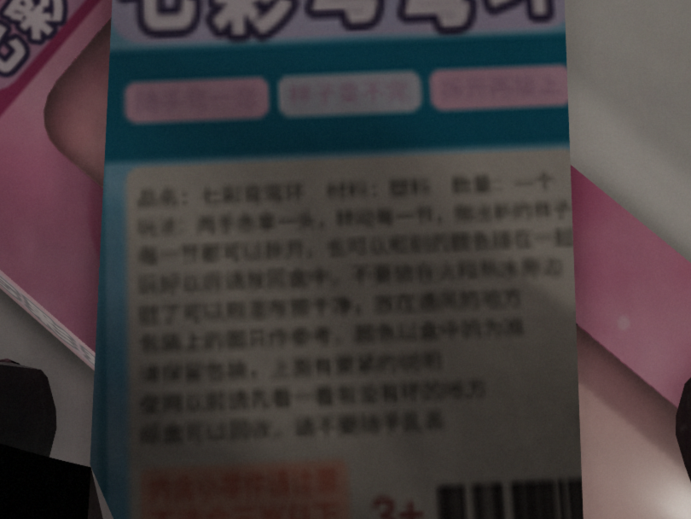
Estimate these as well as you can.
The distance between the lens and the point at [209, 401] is 0.122 m.
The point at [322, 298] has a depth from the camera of 0.124 m.
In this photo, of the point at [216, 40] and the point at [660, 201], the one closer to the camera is the point at [216, 40].
